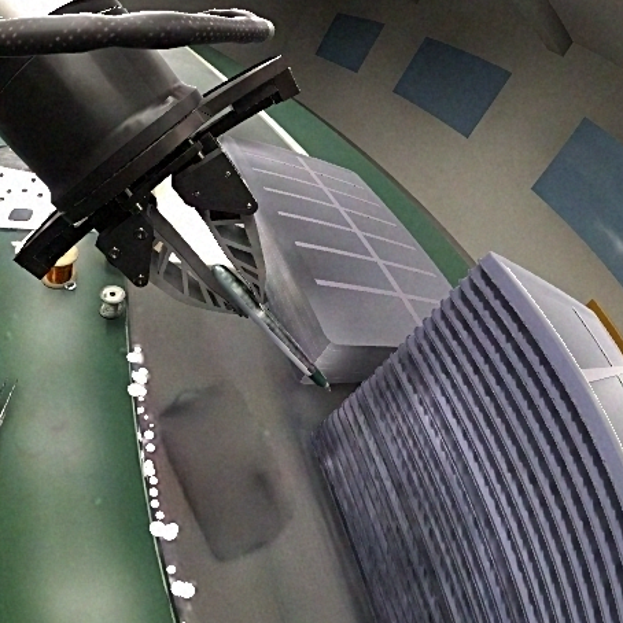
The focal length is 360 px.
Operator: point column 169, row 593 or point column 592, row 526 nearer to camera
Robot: point column 592, row 526
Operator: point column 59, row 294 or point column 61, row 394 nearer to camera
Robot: point column 61, row 394
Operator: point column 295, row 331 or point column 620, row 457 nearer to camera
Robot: point column 620, row 457
